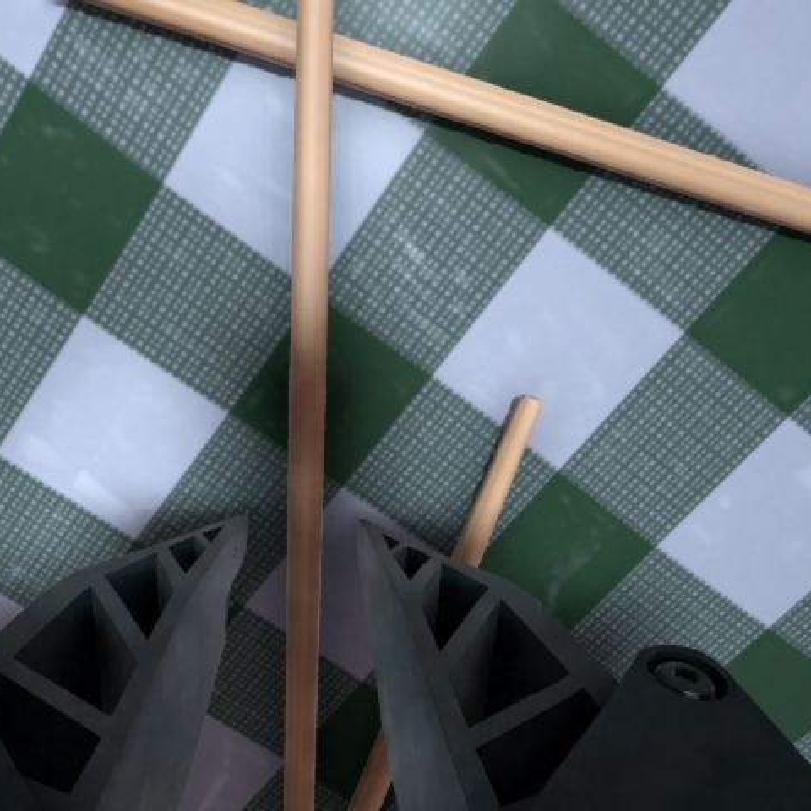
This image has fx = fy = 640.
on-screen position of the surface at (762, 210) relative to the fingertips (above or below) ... above
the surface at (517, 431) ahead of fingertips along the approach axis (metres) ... 0.005
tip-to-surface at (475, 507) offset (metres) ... 0.033 to the right, 0.001 up and 0.007 forward
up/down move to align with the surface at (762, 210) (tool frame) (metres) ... 0.055 up
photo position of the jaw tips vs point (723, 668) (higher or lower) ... higher
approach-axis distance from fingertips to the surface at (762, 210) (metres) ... 0.005
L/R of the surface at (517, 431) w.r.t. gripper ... right
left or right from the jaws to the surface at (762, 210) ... right
